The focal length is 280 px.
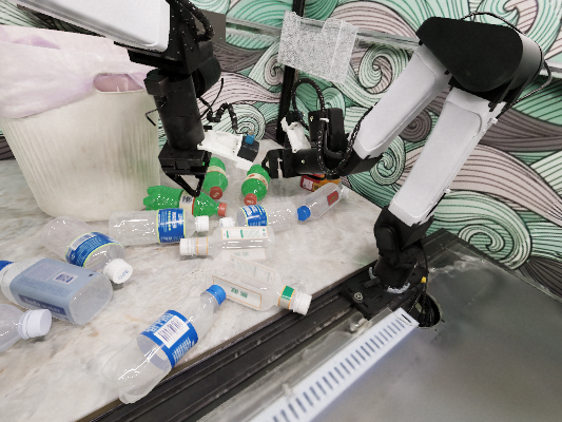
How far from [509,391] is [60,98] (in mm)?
763

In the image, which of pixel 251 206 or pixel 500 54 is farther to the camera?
pixel 251 206

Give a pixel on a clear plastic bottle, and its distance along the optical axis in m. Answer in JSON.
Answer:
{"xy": [0, 328], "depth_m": 0.329}

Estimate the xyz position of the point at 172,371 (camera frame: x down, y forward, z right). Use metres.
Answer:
(0.198, 0.352, -0.132)

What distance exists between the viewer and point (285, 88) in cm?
105.8

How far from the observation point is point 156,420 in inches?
11.95

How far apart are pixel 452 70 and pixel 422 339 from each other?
382 mm

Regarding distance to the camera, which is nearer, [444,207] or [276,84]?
[444,207]

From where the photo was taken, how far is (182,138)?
1.407ft

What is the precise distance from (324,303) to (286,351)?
0.362ft

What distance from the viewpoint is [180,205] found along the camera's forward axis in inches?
22.39

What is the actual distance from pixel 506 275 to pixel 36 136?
0.919m

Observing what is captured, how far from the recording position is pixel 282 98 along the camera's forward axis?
3.569ft

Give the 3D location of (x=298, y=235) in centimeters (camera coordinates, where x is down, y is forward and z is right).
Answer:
(5.5, 60.8, 4.2)

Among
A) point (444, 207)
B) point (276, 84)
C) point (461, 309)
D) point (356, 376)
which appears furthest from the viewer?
point (276, 84)

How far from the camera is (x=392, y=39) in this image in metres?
0.690

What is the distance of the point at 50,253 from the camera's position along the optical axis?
48.6cm

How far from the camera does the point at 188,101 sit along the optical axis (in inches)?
15.65
